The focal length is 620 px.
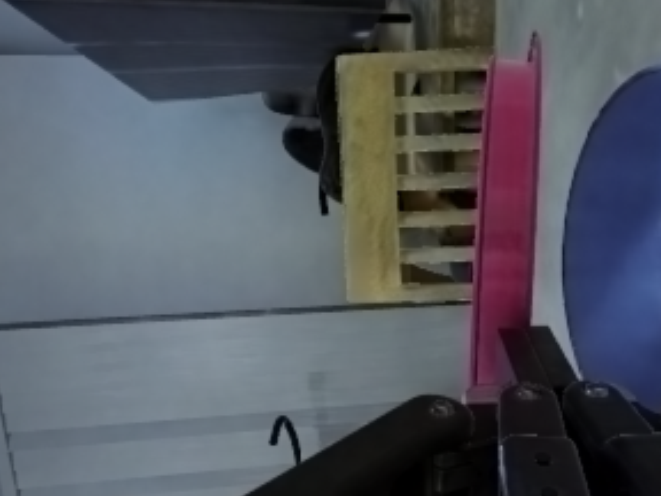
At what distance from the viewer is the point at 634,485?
8.4 cm

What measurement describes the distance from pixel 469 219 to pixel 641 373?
0.816 metres

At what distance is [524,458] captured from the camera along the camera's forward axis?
88 millimetres

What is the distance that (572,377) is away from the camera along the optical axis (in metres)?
0.128

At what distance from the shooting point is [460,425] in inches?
4.28

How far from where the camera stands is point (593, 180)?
0.287 meters

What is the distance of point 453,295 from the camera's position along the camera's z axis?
3.504 feet

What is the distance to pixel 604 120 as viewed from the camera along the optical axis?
26.3 cm

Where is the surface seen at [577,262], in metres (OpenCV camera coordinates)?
(0.126, 0.008, 0.300)

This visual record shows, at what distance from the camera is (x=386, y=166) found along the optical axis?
1100 millimetres

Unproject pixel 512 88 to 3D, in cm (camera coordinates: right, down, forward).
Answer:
(5.7, -4.7, 19.0)
